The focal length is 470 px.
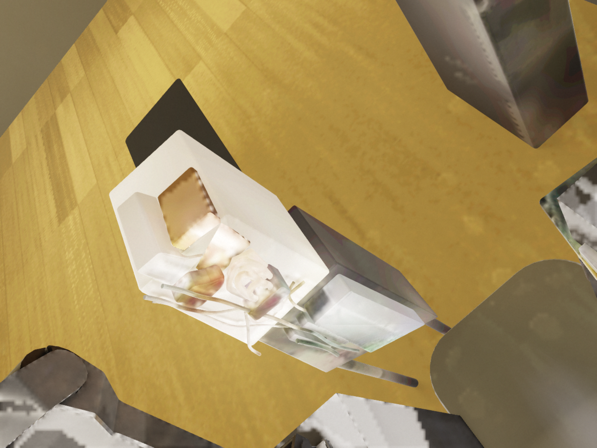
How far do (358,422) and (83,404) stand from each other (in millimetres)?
363

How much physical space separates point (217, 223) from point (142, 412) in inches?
8.53

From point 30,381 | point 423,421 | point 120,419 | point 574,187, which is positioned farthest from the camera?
point 423,421

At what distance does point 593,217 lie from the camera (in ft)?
1.691

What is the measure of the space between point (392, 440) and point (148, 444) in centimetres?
36.7

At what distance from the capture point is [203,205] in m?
0.541

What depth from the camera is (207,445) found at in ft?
1.449

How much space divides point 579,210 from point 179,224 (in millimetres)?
454

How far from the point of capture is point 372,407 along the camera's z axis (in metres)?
0.672

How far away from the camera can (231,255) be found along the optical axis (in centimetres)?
58.5

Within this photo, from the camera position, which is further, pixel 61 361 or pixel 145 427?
pixel 145 427

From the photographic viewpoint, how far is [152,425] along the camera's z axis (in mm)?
409

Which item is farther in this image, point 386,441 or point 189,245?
point 386,441

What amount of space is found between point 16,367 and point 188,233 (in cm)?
22.7

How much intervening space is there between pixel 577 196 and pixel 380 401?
397mm

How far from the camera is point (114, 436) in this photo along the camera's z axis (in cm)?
37.4

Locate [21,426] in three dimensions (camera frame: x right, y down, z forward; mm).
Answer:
(-180, 131, 305)

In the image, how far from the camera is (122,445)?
1.250 feet

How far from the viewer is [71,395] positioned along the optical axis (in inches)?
13.76

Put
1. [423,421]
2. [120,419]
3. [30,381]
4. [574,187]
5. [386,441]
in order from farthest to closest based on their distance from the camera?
[423,421] → [386,441] → [574,187] → [120,419] → [30,381]

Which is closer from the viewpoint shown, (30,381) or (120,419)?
(30,381)

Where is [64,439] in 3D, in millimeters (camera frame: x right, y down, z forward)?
(-177, 163, 357)

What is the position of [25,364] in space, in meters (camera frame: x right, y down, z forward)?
(-0.200, 0.103, 0.346)
